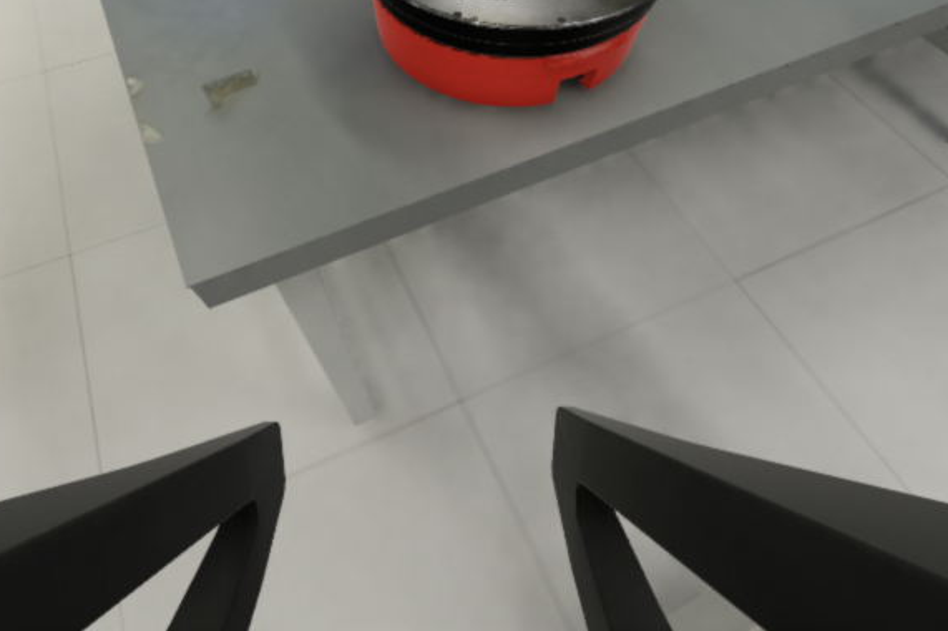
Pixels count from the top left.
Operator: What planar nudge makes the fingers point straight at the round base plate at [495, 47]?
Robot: 4.5 centimeters right; 11.3 centimeters up.
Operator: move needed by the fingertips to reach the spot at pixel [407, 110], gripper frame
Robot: 1.5 centimeters left; 7.7 centimeters up; 32.9 centimeters forward.
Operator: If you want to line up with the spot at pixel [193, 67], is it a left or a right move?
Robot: Left.
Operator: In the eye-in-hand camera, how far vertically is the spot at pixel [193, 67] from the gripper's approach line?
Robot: 11.1 centimeters up.
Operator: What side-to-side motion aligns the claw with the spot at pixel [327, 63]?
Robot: 8.0 centimeters left.
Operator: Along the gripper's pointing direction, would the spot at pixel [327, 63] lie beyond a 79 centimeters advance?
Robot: Nope.
